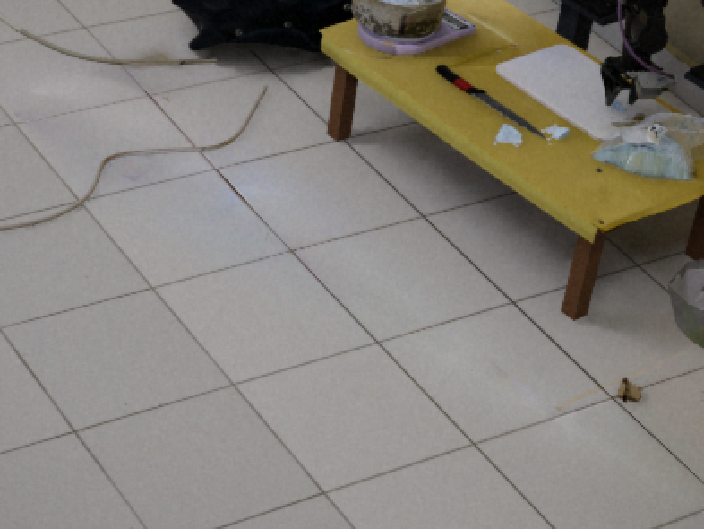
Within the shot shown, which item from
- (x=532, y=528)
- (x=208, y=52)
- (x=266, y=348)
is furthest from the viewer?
(x=208, y=52)

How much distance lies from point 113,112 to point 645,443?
1350 mm

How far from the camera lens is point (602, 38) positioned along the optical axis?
15.136 ft

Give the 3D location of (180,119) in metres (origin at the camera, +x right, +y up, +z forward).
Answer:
(-0.355, 0.299, 4.113)

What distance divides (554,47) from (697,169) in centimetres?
46.5

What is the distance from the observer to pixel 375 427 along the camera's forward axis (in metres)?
3.389

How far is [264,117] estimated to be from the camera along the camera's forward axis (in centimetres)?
415.8

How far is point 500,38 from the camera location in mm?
4064

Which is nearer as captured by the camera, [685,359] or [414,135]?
[685,359]

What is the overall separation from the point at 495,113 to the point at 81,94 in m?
0.901

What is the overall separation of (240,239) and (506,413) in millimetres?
656

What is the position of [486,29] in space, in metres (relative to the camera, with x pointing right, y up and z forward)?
(0.275, 0.480, 4.088)

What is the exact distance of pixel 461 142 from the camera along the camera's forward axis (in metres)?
3.745

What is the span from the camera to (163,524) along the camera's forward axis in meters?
3.135

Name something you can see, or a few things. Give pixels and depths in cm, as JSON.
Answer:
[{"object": "lilac kitchen scale", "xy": [454, 26], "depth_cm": 403.7}, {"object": "metal pot", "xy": [409, 18], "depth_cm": 390.9}, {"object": "knife", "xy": [486, 99], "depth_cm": 384.6}]

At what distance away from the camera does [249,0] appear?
14.272ft

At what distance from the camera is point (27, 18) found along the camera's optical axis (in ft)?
14.349

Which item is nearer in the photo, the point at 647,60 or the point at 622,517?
the point at 622,517
